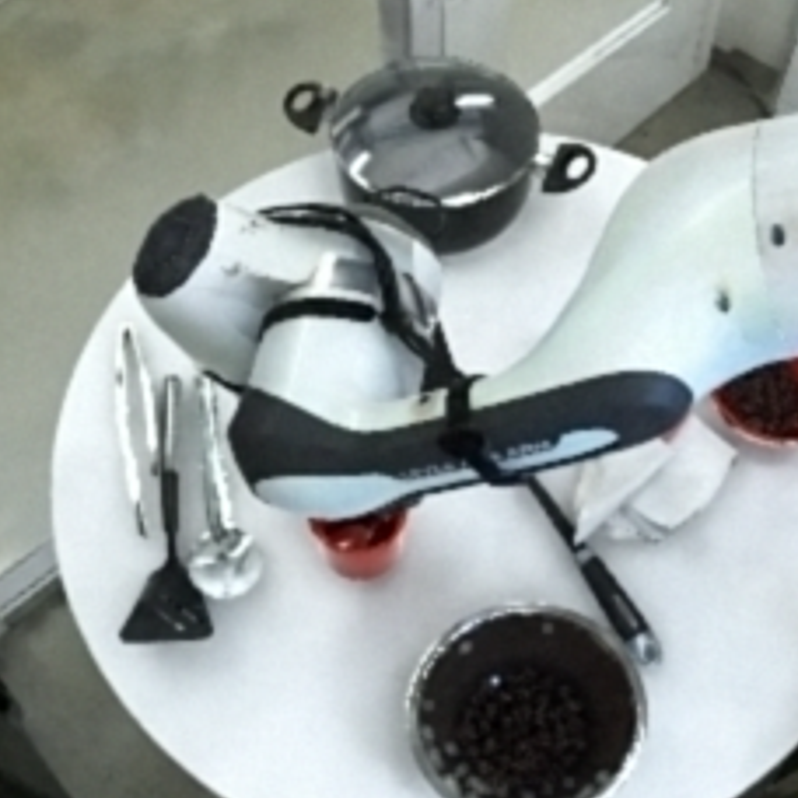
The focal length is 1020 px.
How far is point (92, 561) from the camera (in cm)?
95.4
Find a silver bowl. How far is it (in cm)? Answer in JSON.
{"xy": [586, 659], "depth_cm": 82.7}
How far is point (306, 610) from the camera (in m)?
0.915
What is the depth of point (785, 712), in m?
0.816
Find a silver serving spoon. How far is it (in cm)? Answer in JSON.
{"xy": [239, 561], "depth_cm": 94.7}
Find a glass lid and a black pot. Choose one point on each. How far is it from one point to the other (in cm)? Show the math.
Glass lid: at (446, 131), depth ≈ 114.2 cm
Black pot: at (477, 225), depth ≈ 114.0 cm
Offset in the image plane ≈ 11.3 cm
Depth offset = 114.2 - 114.0 = 0.2 cm
Straight-line distance = √(offset in the image plane² + depth offset²) = √(11.3² + 0.2²) = 11.3 cm
